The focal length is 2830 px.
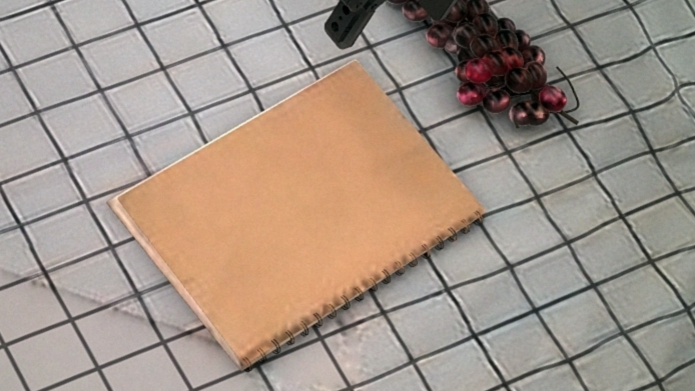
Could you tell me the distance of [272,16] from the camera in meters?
1.953

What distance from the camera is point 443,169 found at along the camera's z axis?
1.901 m

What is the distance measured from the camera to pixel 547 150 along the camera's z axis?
193.7cm

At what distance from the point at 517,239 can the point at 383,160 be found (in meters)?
0.104

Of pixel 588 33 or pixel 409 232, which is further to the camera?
pixel 588 33

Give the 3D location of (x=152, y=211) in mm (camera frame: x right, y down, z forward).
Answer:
(-127, 10, 1841)

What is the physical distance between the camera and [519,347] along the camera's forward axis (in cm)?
185.1

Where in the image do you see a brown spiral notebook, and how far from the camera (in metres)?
[356, 220], 1.867 metres

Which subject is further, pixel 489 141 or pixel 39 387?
pixel 489 141

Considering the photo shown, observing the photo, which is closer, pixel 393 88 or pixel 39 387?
pixel 39 387

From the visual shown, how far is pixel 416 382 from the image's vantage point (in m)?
1.823

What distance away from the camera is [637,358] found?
1.861 meters

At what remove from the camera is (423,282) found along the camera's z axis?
186.3cm

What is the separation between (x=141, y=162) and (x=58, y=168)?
5.6 centimetres

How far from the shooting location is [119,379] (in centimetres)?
178.4

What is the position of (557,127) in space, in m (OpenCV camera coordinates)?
(0.145, -0.047, 1.948)

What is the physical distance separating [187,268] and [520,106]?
26.8 cm

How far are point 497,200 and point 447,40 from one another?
12.3cm
